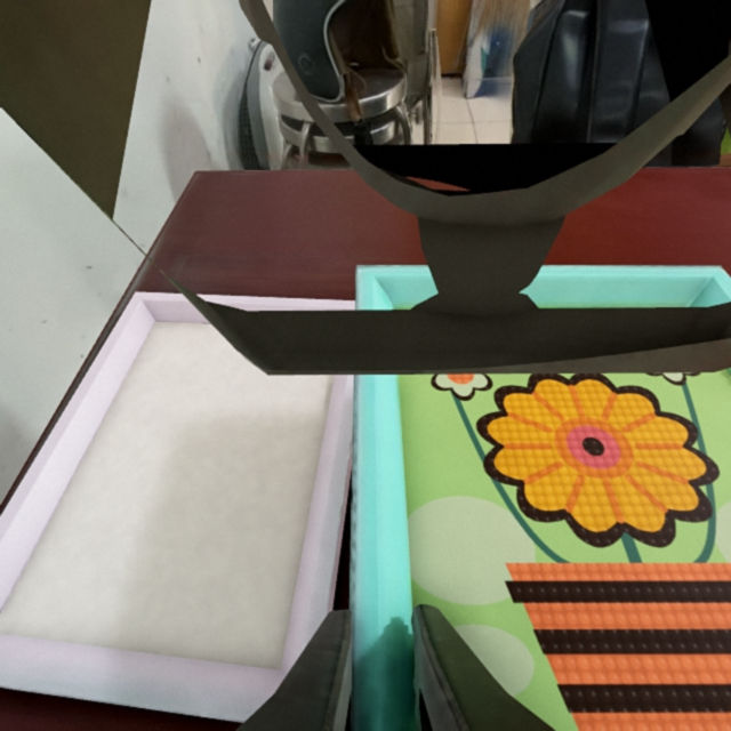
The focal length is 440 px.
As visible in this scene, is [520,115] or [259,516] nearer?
[259,516]

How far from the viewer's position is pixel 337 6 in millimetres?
785

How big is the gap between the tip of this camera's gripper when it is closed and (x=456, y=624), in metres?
0.018

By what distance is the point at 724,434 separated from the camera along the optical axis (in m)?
0.130

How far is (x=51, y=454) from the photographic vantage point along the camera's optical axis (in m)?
0.193

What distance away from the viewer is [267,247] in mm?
295

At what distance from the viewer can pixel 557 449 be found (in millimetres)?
127

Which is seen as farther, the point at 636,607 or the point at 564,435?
the point at 564,435

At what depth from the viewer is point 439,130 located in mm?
1444

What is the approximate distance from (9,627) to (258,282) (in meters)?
0.197

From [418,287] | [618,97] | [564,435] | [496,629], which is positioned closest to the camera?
[496,629]

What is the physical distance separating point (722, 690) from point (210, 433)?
19.0 cm

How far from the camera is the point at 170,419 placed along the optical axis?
211 mm

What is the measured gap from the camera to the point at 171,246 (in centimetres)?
30.1

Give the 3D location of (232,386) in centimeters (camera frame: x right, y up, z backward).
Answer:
(-6.7, -1.1, -22.2)

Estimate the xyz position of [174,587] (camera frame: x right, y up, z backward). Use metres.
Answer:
(-0.072, -0.084, -0.166)

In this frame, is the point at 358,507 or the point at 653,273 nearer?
the point at 358,507

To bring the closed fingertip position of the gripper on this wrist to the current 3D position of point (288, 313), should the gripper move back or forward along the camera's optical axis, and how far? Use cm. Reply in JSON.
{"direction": "back", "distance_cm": 7.3}

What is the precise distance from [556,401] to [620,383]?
24mm

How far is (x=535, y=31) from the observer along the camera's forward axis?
1.878 feet

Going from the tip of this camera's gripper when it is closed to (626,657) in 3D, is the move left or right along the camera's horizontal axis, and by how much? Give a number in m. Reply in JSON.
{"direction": "right", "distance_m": 0.053}

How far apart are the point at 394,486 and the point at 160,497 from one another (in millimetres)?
123

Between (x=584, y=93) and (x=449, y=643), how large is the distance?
0.758 m

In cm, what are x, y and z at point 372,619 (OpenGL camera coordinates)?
(0.2, -5.3, -9.1)

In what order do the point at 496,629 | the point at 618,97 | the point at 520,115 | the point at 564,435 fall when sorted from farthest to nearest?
the point at 520,115 → the point at 618,97 → the point at 564,435 → the point at 496,629

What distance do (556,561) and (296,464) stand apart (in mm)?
116

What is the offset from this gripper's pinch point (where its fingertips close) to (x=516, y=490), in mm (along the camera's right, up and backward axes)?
(37, 23, -25)
